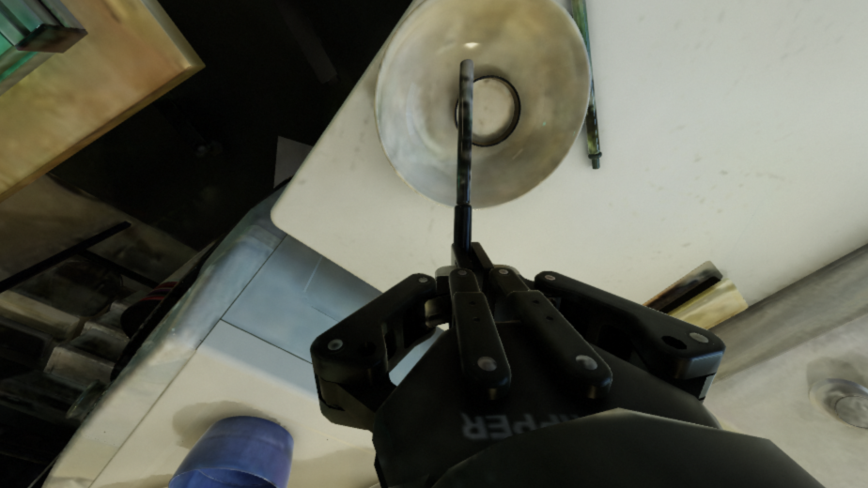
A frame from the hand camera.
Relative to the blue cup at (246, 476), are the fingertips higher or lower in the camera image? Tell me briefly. In the camera image, the fingertips appear higher than the blue cup at (246, 476).
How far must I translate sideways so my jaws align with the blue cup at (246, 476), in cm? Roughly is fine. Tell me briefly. Something like 23cm to the left.
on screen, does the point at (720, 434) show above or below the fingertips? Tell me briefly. In the photo, the point at (720, 434) is below the fingertips.
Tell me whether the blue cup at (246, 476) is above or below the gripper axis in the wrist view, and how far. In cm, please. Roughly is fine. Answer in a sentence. The blue cup at (246, 476) is 31cm down.
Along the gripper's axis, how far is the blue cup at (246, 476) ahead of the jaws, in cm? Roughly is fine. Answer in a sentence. It's 6cm.
